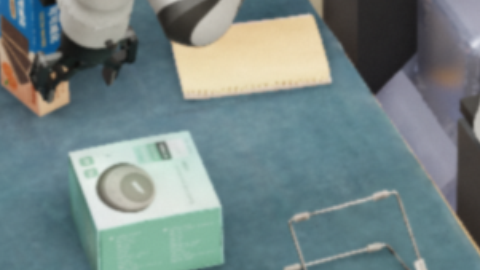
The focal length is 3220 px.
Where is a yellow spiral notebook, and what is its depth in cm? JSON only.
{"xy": [255, 61], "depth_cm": 447.0}
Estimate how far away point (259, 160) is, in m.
4.303
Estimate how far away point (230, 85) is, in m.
4.427
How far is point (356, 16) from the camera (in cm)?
469.5
